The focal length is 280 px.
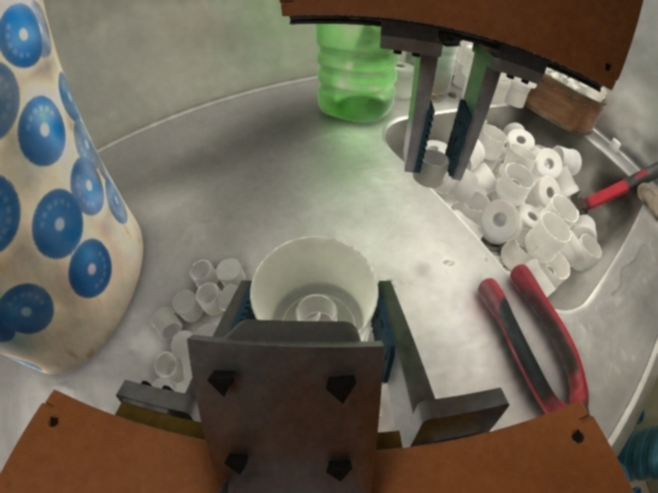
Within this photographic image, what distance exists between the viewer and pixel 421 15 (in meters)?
0.079

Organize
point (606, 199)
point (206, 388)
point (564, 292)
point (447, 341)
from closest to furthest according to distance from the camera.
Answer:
point (206, 388) → point (447, 341) → point (564, 292) → point (606, 199)

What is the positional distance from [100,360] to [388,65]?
1.426ft

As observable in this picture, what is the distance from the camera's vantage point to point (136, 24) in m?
0.267

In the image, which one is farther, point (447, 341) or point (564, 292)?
point (564, 292)

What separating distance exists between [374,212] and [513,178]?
1.036 ft

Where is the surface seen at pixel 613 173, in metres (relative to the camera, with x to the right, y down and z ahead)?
(0.618, -0.159, 0.379)

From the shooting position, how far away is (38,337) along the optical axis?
11.8 cm

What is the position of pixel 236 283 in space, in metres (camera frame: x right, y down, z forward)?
(-0.070, 0.028, 0.207)

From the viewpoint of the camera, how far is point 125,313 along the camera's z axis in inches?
7.74

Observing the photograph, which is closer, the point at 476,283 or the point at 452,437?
the point at 452,437

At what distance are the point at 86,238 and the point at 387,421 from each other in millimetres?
240

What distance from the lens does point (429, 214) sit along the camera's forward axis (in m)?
0.259

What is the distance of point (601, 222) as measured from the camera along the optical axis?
43.3 cm

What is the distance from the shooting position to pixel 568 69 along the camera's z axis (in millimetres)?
79

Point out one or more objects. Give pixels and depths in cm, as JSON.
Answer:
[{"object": "white cap", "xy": [505, 209], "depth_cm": 32.2}, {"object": "white hollow cylinder", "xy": [308, 283], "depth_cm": 17.1}]

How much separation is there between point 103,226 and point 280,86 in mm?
404

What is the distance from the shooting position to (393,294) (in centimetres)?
12.0
